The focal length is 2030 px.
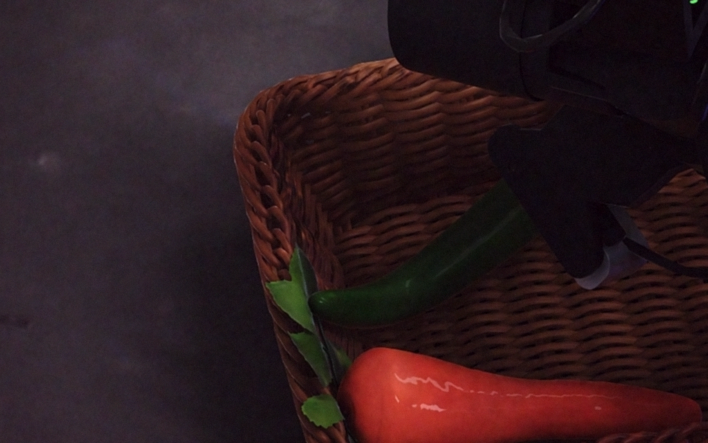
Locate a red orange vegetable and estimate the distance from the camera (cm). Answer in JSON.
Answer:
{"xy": [385, 412], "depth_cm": 70.2}

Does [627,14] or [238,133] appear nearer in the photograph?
[627,14]

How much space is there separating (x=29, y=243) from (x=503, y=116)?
20.0 cm

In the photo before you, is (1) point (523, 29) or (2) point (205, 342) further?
(2) point (205, 342)

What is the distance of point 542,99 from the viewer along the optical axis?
65.4cm

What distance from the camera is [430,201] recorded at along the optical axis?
2.675 feet

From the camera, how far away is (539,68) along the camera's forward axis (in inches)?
24.65

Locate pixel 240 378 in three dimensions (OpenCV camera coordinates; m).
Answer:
(-0.044, 0.061, 0.789)

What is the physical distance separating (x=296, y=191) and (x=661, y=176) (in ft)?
0.554

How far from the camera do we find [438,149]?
81.1cm

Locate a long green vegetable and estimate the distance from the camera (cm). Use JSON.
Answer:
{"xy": [438, 263], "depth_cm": 77.1}

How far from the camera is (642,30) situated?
0.581 meters

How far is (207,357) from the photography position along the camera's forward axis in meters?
0.795

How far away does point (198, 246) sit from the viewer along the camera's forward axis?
32.42 inches

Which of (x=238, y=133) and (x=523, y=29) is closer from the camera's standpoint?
(x=523, y=29)

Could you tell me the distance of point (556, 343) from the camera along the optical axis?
777 mm

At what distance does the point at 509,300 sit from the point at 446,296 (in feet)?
0.096

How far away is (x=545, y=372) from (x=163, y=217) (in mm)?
174

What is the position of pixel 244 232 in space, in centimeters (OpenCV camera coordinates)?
(-4.5, 0.4, 82.6)
